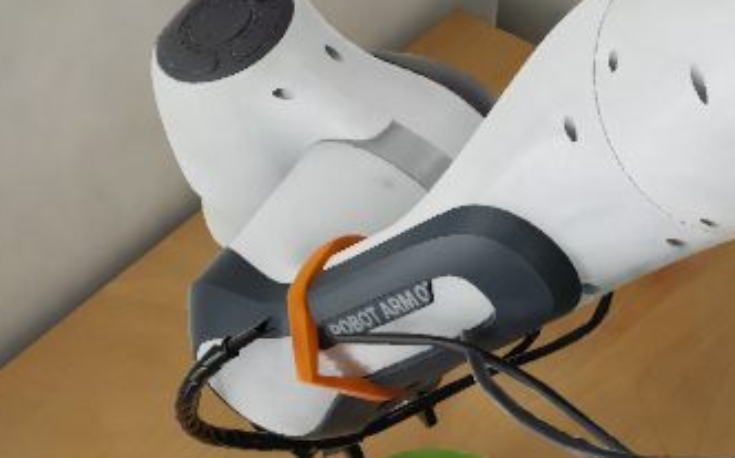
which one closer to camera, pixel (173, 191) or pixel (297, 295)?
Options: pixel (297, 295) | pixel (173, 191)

pixel (297, 295)

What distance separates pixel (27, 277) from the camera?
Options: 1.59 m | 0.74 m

1.59 m

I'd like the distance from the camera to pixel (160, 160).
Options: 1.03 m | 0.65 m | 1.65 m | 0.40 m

1.65 m

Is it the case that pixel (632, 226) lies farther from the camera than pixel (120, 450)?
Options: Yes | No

No

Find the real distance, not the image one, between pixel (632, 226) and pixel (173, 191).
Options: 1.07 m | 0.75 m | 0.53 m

0.75 m

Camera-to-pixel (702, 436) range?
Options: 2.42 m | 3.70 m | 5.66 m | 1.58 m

1.58 m

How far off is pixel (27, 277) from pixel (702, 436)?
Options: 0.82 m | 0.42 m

0.42 m

